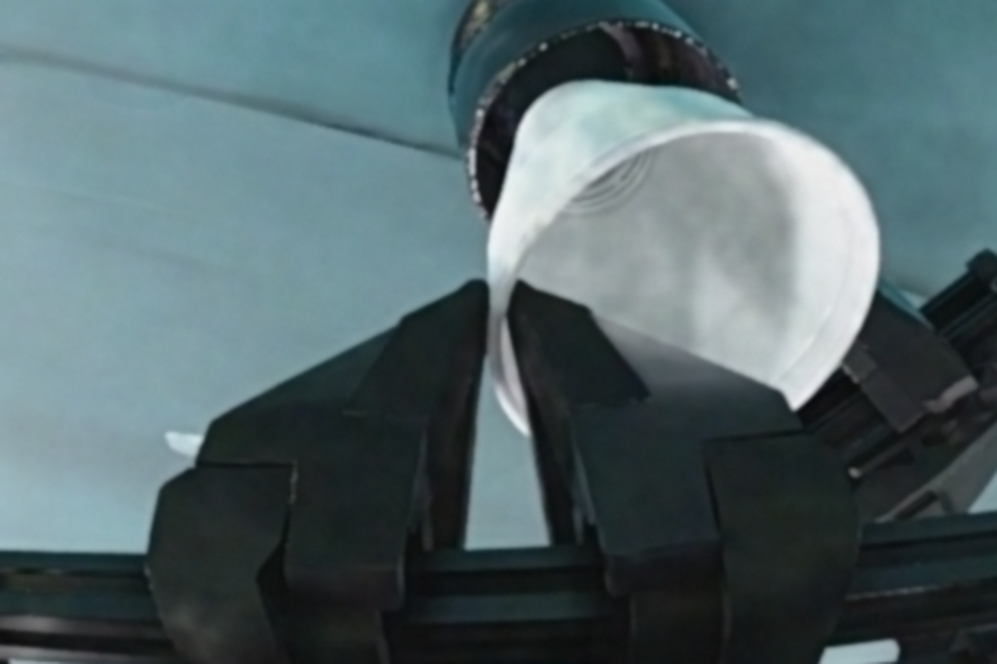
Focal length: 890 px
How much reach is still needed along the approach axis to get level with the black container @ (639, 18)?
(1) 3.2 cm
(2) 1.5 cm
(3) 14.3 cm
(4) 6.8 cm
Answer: (4)
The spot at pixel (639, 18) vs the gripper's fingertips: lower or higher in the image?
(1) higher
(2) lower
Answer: (1)
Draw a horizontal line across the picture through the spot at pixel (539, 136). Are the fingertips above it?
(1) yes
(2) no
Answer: (2)
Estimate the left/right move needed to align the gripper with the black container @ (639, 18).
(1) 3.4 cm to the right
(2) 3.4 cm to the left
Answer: (1)
